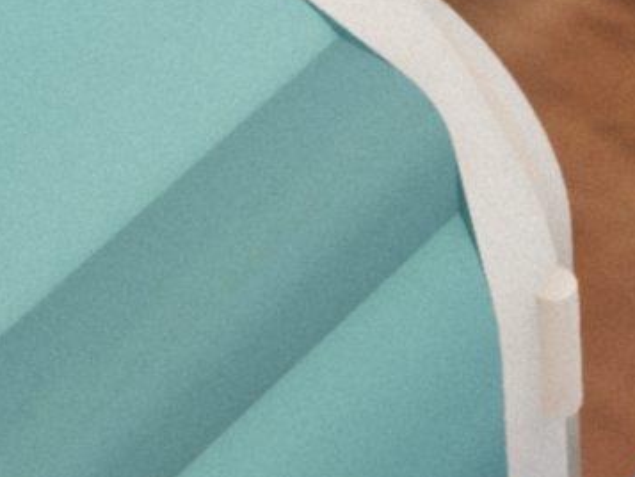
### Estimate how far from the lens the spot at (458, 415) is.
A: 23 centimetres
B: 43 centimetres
B

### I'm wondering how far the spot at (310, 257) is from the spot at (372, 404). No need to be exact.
2 centimetres.

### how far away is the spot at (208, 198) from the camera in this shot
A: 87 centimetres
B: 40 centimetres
B

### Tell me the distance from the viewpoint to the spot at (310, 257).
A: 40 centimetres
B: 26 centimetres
A

